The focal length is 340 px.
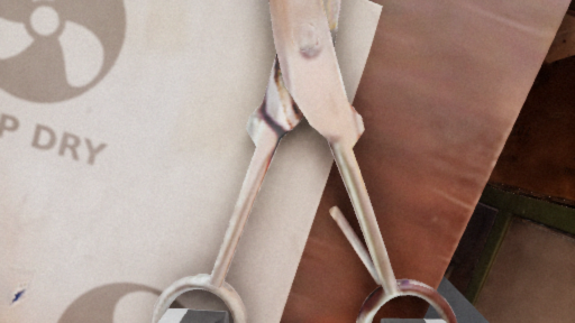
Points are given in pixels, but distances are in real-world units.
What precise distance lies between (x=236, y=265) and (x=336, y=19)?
0.07m

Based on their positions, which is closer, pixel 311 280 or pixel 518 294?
pixel 311 280

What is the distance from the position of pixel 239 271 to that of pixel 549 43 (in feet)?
0.32

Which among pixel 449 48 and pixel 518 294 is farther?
pixel 518 294

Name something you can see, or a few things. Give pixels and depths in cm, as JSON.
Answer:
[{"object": "metal scissors", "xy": [295, 94], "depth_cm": 8.0}]

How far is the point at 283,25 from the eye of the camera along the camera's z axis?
7.9 cm

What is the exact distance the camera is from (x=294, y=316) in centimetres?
9.4

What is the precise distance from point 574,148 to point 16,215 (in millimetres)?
764

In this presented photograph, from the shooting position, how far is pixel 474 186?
0.290 ft

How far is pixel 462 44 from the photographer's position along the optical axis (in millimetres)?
86

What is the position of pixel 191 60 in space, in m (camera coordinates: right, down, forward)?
(-0.025, -0.026, 0.088)

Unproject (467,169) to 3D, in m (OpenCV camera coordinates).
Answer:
(0.046, 0.002, 0.088)

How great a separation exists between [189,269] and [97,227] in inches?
1.06

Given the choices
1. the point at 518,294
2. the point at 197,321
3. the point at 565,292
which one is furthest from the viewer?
the point at 518,294

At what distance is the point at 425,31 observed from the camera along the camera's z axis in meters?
0.09

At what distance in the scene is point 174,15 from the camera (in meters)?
0.09

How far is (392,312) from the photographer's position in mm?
92

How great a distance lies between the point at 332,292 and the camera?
93 millimetres
